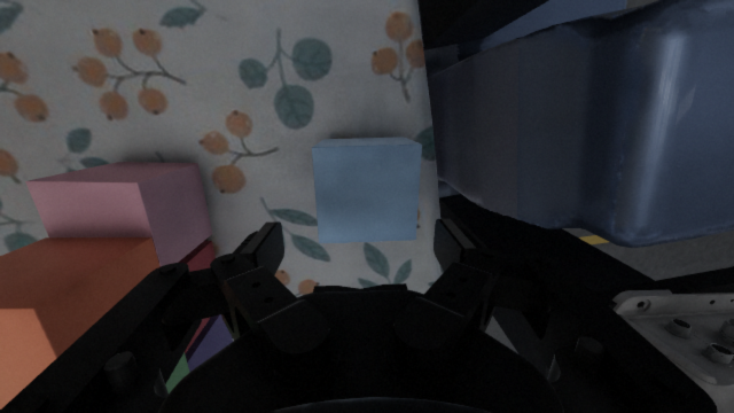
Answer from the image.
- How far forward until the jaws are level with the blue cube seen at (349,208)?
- ~30 mm.
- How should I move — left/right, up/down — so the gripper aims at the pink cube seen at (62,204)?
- Left by 193 mm; up by 9 mm.
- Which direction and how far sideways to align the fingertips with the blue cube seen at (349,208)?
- Left by 7 mm.
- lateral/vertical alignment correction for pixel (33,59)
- Left by 250 mm; up by 105 mm.
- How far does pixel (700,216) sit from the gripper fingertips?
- ~319 mm.
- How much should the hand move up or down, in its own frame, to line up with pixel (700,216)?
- Down by 22 mm.
